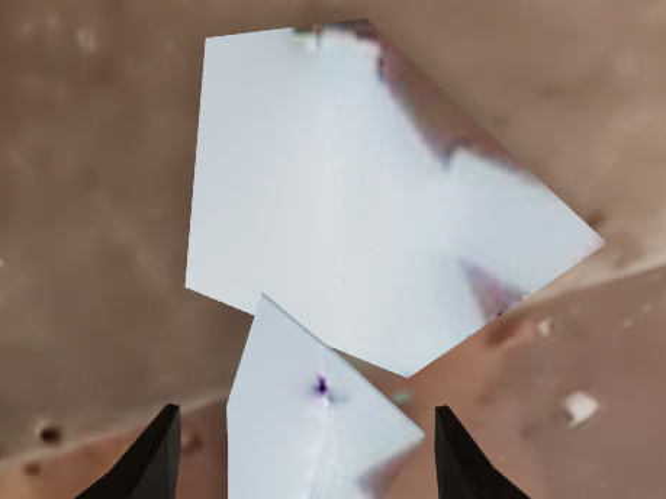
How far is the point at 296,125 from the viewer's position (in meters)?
0.151

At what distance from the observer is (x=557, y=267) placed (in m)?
0.158

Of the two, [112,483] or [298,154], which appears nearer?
[112,483]

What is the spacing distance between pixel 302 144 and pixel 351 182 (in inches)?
0.57

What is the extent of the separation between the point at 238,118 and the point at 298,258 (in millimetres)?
36

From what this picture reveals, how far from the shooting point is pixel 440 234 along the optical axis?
157 millimetres

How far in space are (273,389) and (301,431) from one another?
13mm

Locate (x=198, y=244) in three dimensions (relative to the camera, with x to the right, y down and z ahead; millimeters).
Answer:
(-32, -2, 158)

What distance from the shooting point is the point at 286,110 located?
151 mm

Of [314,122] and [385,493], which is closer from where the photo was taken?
[314,122]

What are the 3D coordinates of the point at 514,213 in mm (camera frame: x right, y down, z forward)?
(43, -9, 155)

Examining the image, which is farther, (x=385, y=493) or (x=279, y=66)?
(x=385, y=493)

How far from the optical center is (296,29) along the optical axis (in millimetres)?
147

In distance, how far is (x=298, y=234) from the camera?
6.18 inches

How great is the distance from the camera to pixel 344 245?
0.158 m

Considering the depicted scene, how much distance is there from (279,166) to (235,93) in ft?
0.064

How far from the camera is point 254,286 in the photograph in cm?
16.0
